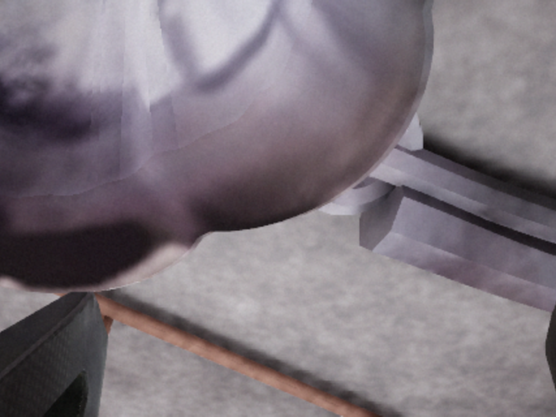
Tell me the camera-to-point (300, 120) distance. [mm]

155

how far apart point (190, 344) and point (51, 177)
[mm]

160

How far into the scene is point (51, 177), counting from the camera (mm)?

181

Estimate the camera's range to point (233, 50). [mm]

165

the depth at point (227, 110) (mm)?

164

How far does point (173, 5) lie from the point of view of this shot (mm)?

184

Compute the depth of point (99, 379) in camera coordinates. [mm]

116

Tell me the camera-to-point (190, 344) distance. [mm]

323

